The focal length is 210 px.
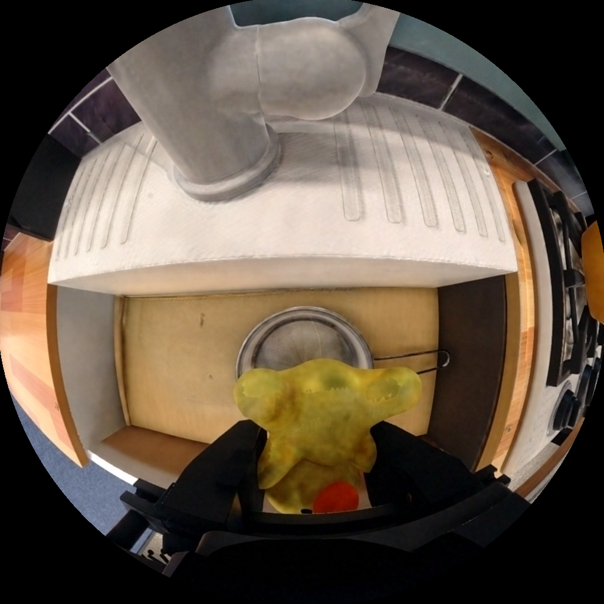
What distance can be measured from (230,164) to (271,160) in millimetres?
18

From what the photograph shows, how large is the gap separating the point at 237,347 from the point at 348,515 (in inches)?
6.07

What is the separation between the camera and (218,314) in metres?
0.17

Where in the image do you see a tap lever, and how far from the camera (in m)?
(313, 71), 0.027 m

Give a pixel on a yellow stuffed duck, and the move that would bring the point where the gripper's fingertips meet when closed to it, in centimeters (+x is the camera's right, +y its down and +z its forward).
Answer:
[317,459], offset (-0.1, -1.0, -1.7)

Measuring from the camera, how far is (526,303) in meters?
0.07

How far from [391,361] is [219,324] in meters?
0.15

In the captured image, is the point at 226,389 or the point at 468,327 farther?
the point at 226,389

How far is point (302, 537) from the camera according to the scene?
2.3cm

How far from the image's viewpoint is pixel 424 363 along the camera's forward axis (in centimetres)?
16.2

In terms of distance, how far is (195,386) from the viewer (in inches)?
6.47

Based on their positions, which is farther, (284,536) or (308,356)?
(308,356)

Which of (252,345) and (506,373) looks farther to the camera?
(252,345)

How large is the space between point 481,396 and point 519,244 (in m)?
0.10

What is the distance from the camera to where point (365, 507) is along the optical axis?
0.275 ft

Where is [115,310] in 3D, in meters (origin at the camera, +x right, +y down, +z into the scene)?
(-0.192, 0.009, 0.158)

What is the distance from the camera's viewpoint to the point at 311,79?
3.0 centimetres

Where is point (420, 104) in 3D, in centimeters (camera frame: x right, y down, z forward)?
(7.8, -13.0, 7.8)

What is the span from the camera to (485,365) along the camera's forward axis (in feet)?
0.33
